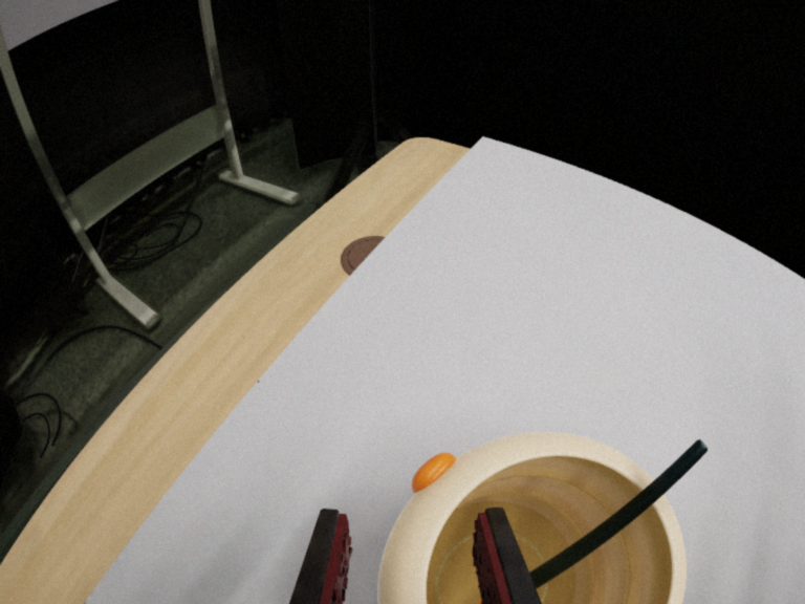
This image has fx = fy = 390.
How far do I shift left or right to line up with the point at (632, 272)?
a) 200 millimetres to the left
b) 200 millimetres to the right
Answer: b)
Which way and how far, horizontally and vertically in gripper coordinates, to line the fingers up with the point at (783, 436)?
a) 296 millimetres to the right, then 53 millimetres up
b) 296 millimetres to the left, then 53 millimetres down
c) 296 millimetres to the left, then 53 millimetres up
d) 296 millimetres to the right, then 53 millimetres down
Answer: d)
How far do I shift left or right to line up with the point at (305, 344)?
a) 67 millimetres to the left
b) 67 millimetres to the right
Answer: a)
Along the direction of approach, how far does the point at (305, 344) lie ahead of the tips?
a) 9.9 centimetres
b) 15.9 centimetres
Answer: b)
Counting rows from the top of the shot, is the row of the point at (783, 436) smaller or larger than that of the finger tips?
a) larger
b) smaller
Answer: b)
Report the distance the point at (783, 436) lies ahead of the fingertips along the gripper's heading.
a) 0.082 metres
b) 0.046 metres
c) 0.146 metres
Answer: a)
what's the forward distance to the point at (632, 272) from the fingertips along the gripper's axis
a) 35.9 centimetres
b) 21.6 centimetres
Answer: b)
